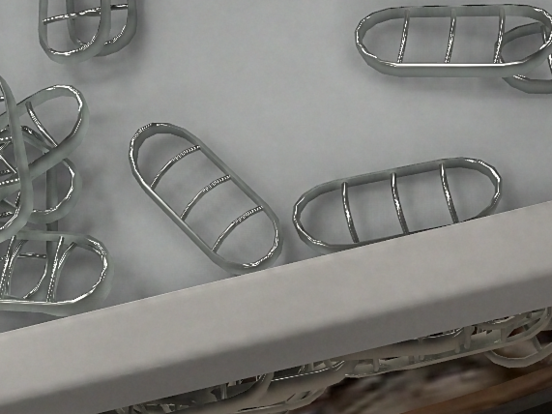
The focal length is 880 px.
Pixel (39, 64) has a depth from the camera of 267 mm.
Pixel (39, 64) lies at a distance from pixel (164, 356) of about 109 mm.
From the camera's viewpoint, the closer of pixel (282, 78) and pixel (170, 385) is pixel (170, 385).
The Euclidean distance from pixel (11, 394) to pixel (170, 385) measures 38 mm.
Pixel (421, 170) and pixel (282, 78) sit about 50 mm from each other.
From the lens, pixel (11, 394) is about 207 mm away.
The photo places pixel (164, 356) at a depth of 205 mm.
